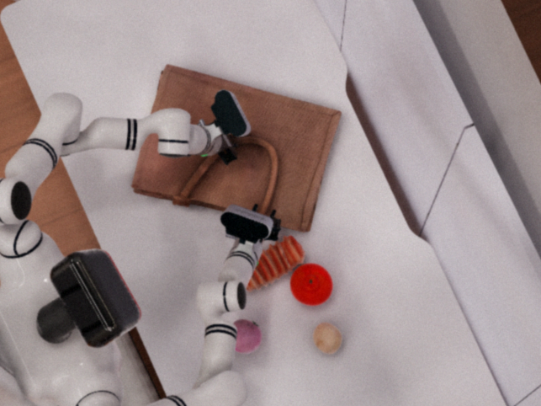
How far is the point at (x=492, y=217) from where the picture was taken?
roughly 3.7 m
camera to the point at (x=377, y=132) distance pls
roughly 4.6 m
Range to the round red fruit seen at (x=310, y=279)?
roughly 4.4 m
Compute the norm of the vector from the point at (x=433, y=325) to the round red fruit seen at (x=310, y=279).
roughly 0.3 m
